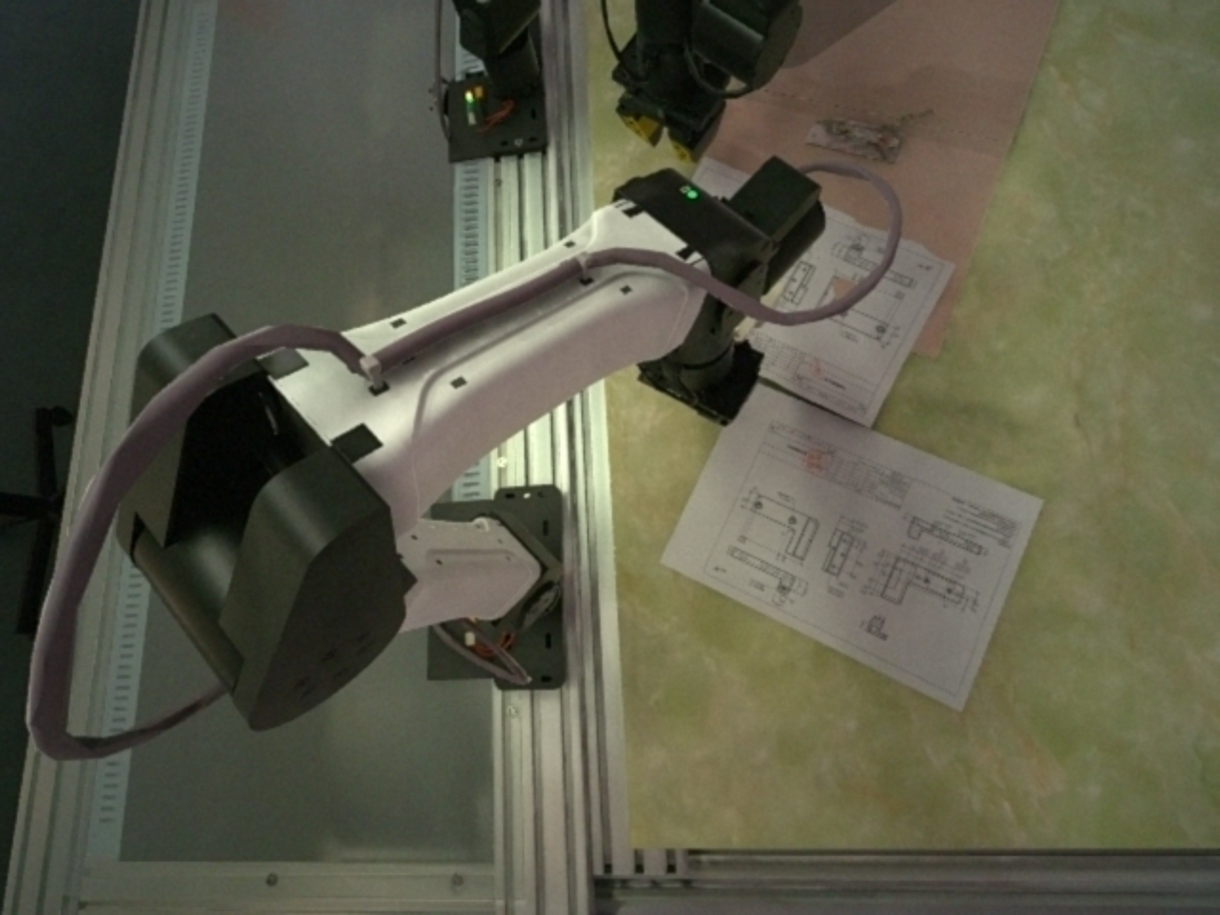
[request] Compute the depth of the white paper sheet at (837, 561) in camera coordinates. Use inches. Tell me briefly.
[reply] The camera is separated from the white paper sheet at (837, 561) by 22.1 inches.
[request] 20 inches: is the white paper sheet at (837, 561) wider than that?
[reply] no
